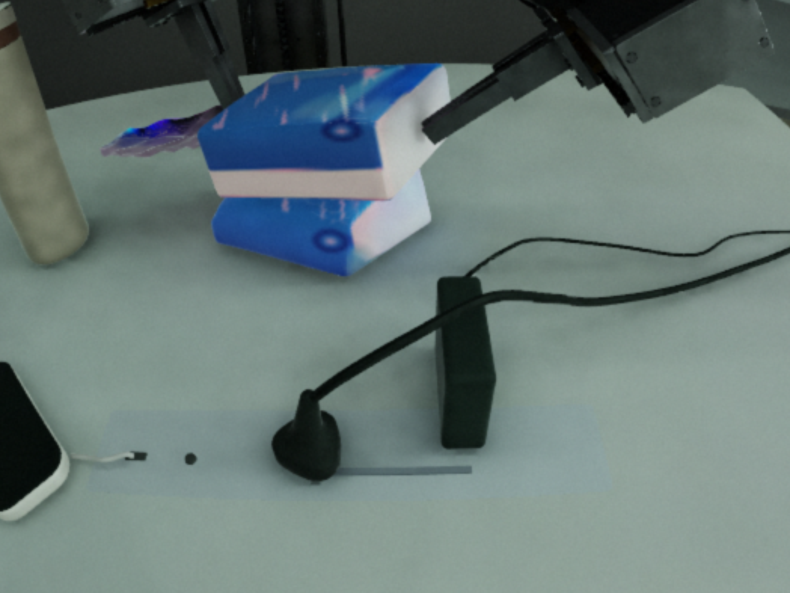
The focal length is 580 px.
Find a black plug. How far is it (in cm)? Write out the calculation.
Location: (305, 436)
Endpoints: (292, 473), (330, 414)
Size in pixels = sqrt((330 - 292)^2 + (473 - 414)^2) = 70 px
Physical size: about 3.7 cm
Depth = focal length * physical size / size in pixels = 580 * 3.7 / 70 = 30.7 cm
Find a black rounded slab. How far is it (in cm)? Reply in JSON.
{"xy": [6, 447], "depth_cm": 29.0}
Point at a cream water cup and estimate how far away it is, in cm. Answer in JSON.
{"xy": [56, 213], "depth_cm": 40.8}
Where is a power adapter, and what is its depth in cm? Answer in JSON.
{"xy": [457, 346], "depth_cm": 27.2}
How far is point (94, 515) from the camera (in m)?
0.277
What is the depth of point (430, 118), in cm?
32.5
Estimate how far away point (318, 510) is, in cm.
28.0
